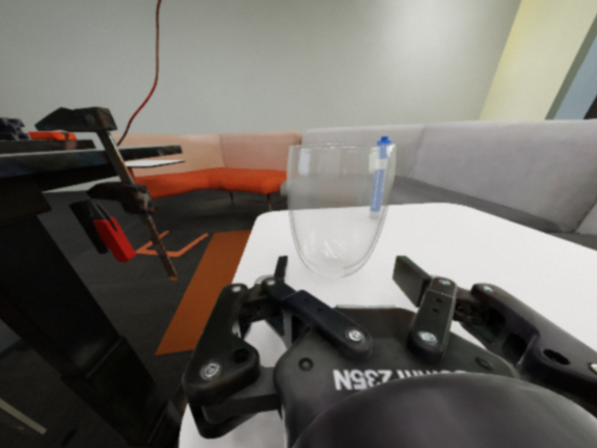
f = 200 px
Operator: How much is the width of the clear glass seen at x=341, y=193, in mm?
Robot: That'd be about 78 mm.
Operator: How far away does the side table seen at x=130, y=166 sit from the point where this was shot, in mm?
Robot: Maybe 1189 mm.
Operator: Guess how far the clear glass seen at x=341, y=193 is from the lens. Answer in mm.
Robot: Roughly 132 mm from the viewpoint.
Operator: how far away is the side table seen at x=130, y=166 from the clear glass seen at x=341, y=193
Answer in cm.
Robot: approx 155.4 cm
